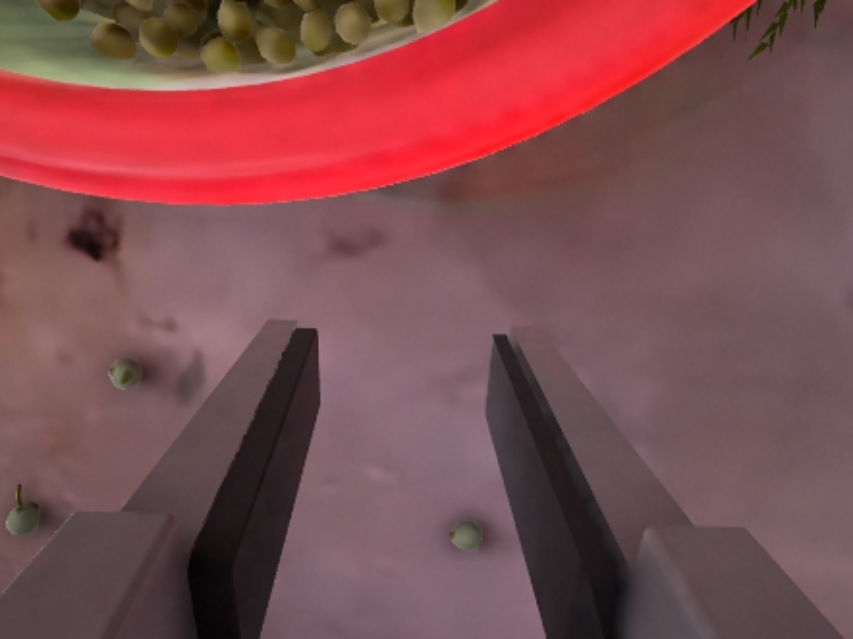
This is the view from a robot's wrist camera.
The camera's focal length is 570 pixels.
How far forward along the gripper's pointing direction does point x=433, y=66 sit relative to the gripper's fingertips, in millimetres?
about 59 millimetres
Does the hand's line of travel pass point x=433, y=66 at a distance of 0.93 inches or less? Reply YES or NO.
NO
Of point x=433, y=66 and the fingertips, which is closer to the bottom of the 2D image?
the fingertips
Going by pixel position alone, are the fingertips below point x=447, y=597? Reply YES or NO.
NO
